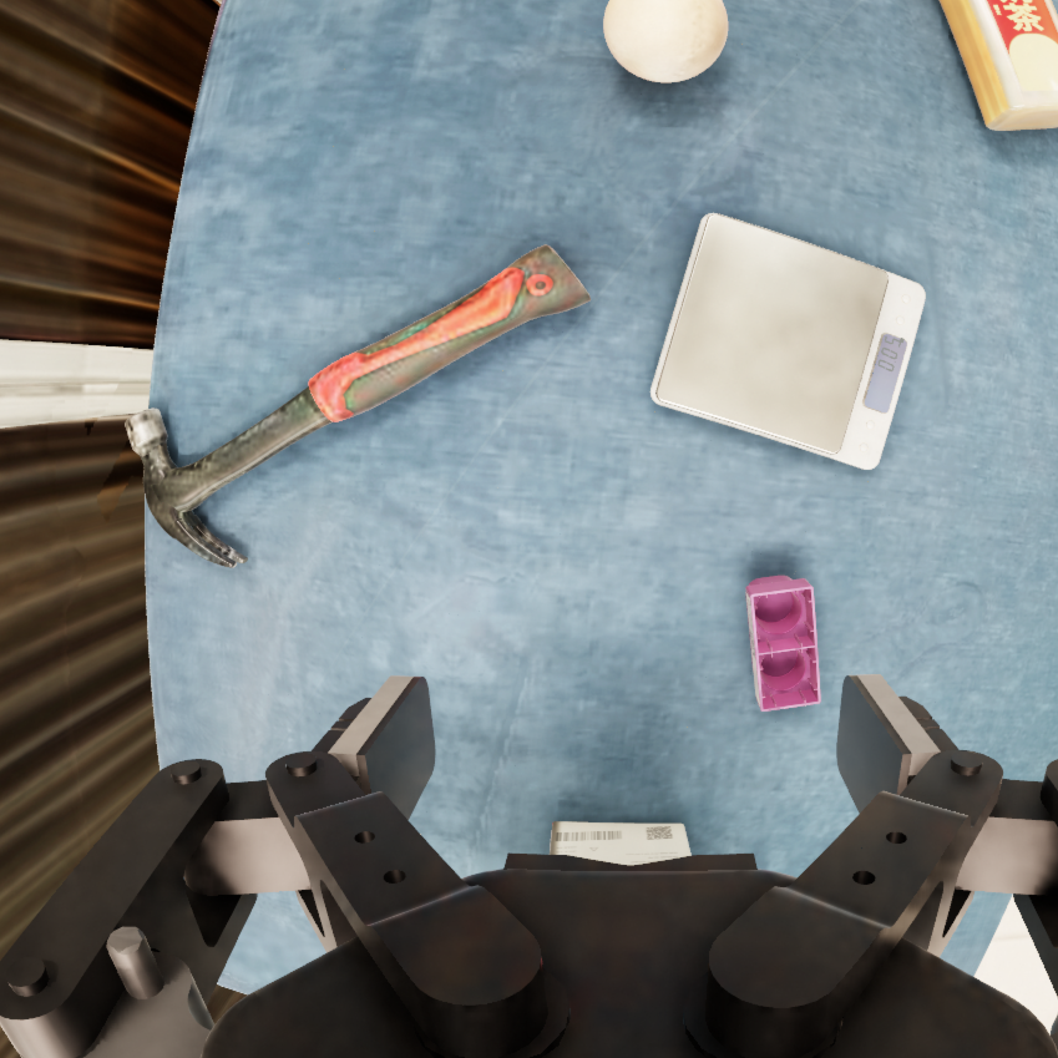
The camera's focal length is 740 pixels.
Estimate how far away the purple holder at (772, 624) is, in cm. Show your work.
Physical size ≈ 6.9 cm
Edge pixels: (777, 575), (790, 707)
Size in the image = √((790 − 777)² + (707 − 575)²) = 133 px
Depth = focal length × physical size ÷ size in the image = 740 × 6.9 ÷ 133 = 38.4 cm
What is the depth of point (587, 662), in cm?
39.7
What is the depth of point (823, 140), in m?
0.35
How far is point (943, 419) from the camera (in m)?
0.37
